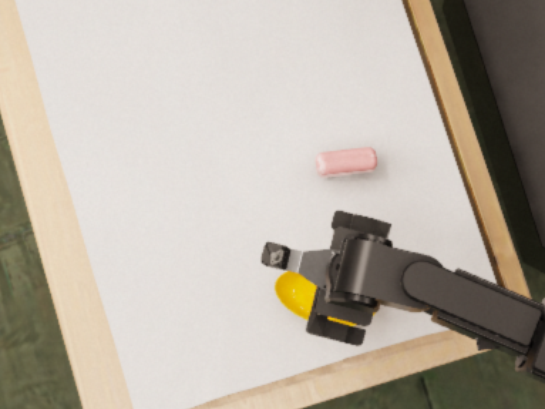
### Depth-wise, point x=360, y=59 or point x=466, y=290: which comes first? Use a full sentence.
Measured from the camera, the closer of point x=360, y=59 and point x=466, y=290 is point x=466, y=290.

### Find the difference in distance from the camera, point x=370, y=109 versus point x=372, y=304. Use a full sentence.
The depth of point x=370, y=109 minus the depth of point x=372, y=304 comes out to 1.1 ft.

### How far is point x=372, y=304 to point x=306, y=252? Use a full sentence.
The actual distance between point x=372, y=304 and point x=306, y=252 is close to 0.4 ft.

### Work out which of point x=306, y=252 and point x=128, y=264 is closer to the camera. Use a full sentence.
Of point x=306, y=252 and point x=128, y=264, the lower depth value goes to point x=306, y=252.

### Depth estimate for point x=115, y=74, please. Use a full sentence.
The camera is separated from point x=115, y=74 by 5.6 ft.

